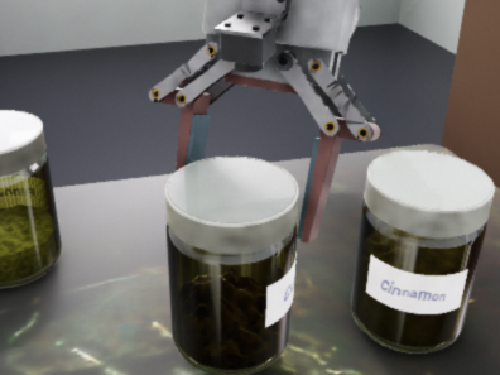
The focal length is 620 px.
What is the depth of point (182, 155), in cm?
38.4
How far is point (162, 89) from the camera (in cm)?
38.1
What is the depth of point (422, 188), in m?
0.373
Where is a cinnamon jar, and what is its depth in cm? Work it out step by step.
Pixel: (400, 298)
Opposite edges: (355, 270), (470, 293)
Size in the image = √((470 − 355)² + (293 − 270)²) = 117 px
Physical size ≈ 7.3 cm
Depth = focal length × physical size ÷ size in the image = 620 × 7.3 ÷ 117 = 38.7 cm
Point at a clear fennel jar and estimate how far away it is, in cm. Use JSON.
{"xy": [0, 231], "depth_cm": 43.5}
